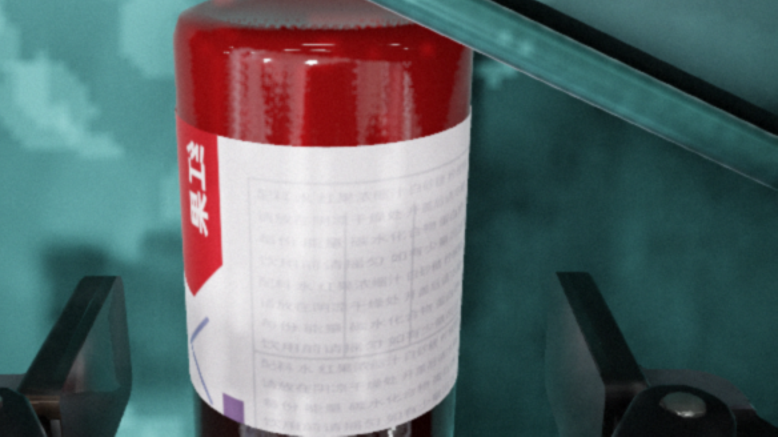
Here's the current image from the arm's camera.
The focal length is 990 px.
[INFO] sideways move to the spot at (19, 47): left by 5 cm
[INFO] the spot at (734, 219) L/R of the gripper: right
